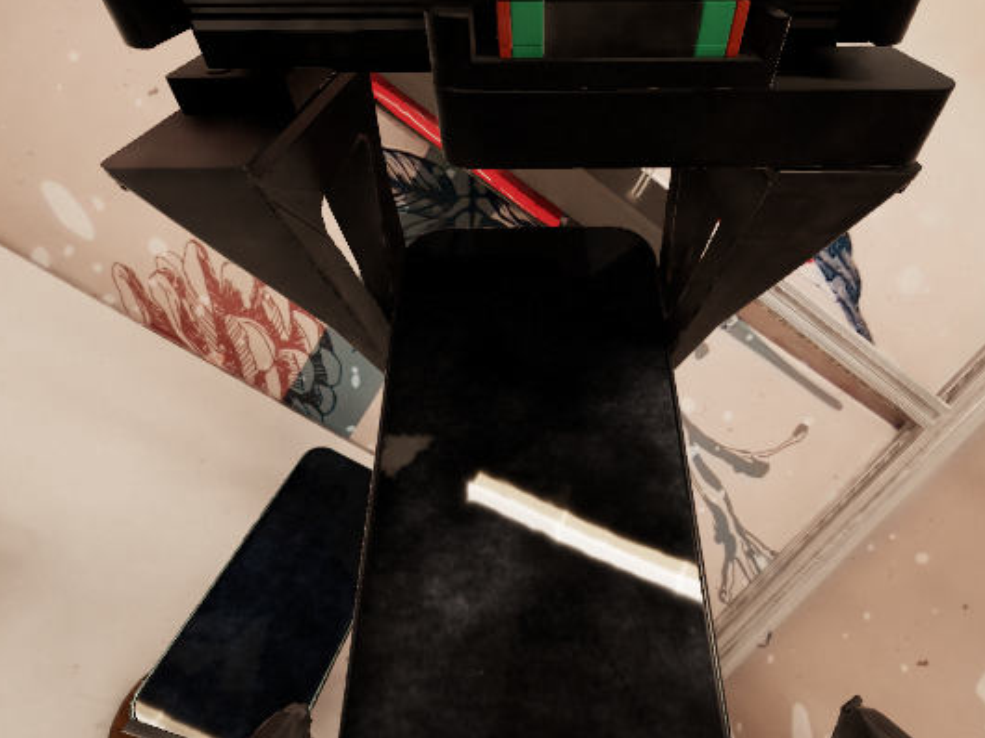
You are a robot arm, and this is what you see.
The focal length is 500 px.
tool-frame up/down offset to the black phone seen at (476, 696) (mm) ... 1 up
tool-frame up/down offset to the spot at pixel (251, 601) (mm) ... 104 down
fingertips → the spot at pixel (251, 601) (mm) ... 229
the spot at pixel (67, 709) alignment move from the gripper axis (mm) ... 238 to the left / 149 down
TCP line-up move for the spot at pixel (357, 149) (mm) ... 50 to the left / 99 up
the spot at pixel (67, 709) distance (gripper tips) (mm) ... 303
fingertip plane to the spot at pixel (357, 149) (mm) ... 69
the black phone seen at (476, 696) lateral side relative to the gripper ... left
